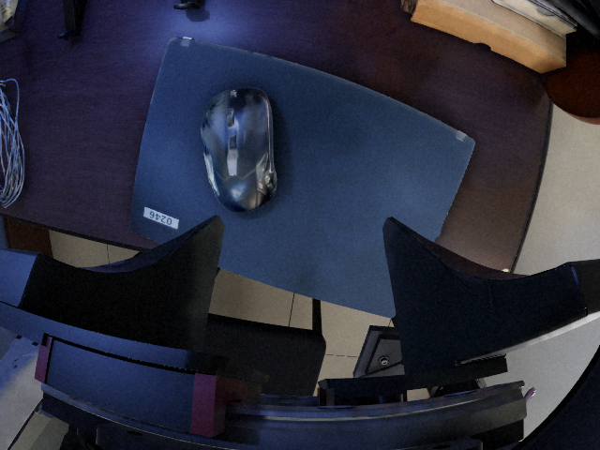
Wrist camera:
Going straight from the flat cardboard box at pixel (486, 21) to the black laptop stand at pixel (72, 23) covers 487 millimetres.
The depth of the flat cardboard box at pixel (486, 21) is 195 millimetres.
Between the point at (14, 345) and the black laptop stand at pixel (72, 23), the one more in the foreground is the point at (14, 345).
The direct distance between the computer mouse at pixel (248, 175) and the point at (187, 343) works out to 171 millimetres.
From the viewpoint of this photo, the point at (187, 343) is 106 millimetres away.
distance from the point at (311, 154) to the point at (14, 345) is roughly 395 millimetres
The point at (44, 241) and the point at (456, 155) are 1774 millimetres apart.
